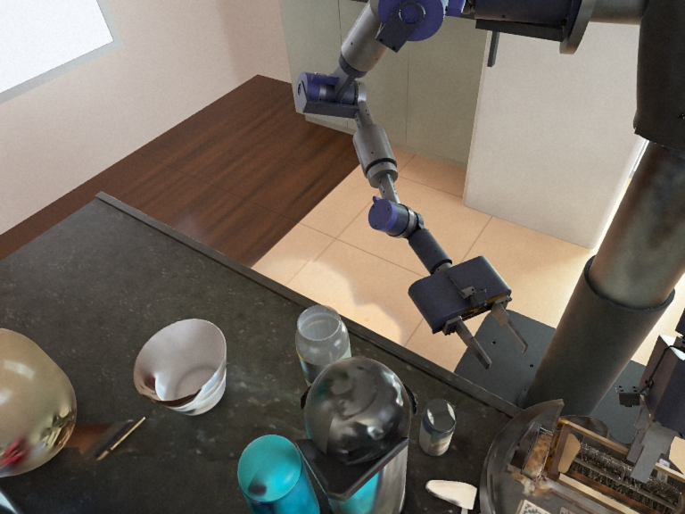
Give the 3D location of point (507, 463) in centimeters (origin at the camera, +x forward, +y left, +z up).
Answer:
(67.6, -24.0, -30.1)

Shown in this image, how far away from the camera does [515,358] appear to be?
1443 millimetres

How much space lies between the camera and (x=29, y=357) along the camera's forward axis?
2.377 feet

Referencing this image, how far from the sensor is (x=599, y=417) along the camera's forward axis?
129.8 cm

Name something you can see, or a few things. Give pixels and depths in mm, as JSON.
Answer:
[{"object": "white container", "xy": [188, 346], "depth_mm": 894}, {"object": "white utensil", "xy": [465, 497], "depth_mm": 701}, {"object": "spice jar", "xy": [434, 445], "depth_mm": 741}, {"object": "turquoise cylindrical container", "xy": [269, 469], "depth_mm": 580}]

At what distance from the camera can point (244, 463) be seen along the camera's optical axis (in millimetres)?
591

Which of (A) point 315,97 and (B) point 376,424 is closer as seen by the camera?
(B) point 376,424

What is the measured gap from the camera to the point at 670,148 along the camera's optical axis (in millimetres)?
643

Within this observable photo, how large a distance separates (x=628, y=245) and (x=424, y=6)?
20.32 inches

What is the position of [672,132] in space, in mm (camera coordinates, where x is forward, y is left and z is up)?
(607, -432, 163)

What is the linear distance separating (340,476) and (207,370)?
50.2 cm

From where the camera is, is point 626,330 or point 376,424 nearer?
point 376,424

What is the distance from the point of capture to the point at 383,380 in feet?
1.646

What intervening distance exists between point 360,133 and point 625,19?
0.497 m

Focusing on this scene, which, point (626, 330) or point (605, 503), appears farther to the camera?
point (626, 330)

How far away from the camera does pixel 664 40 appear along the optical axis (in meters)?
0.552

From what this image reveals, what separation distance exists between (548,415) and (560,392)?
0.452 meters

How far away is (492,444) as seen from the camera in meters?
0.702
